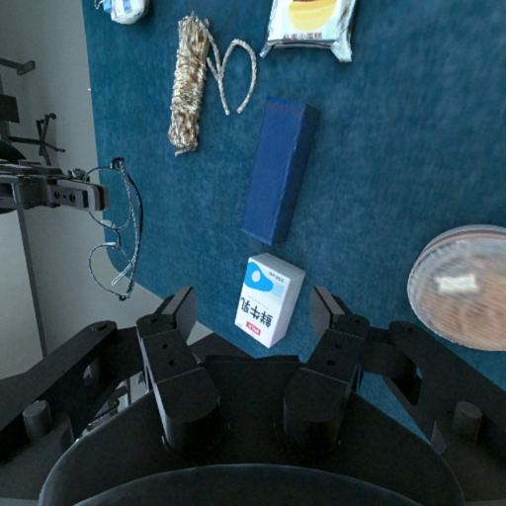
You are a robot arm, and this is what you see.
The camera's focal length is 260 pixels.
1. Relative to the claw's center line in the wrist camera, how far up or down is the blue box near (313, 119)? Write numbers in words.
fourteen centimetres up
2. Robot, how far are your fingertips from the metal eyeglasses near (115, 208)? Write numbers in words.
fifteen centimetres
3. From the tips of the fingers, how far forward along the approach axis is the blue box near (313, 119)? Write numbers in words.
sixteen centimetres
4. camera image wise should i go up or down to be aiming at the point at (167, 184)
up
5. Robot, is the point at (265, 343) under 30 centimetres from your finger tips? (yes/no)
yes
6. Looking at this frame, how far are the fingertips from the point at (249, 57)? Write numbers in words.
thirty-two centimetres
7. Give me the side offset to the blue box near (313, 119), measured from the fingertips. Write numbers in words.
six centimetres to the right
